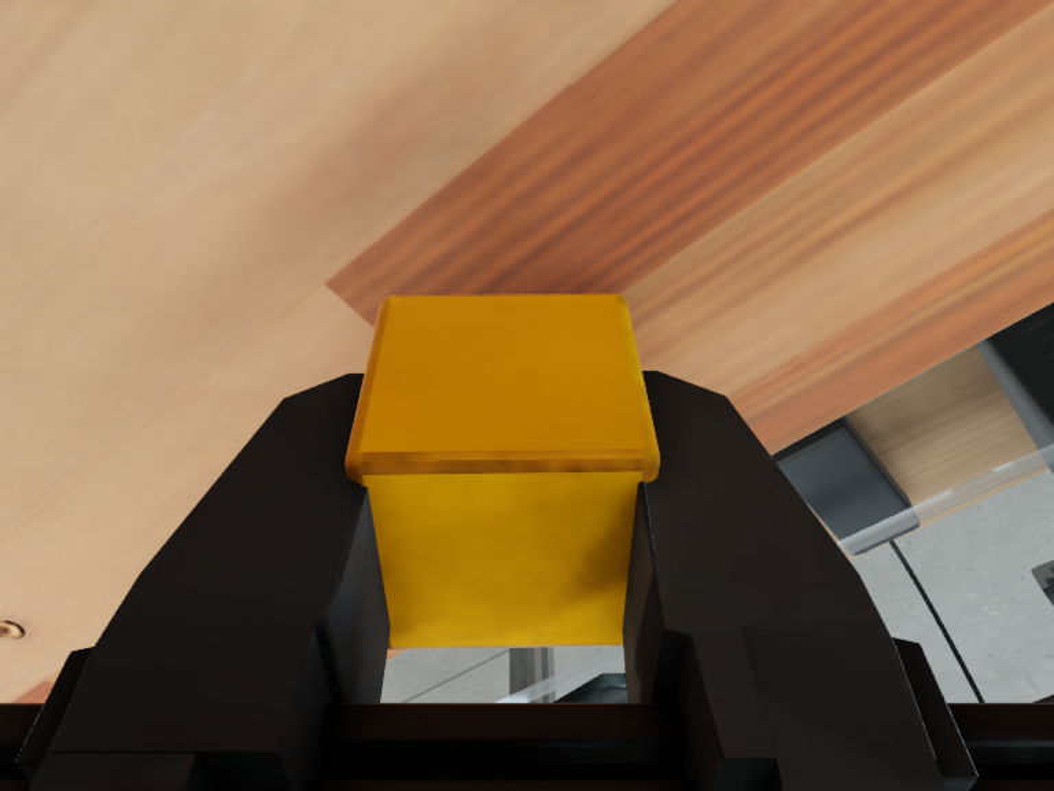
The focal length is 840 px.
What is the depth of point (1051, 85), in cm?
11.5
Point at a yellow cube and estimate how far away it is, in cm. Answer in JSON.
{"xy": [448, 433], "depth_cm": 8.0}
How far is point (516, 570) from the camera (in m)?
0.086
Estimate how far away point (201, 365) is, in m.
0.142
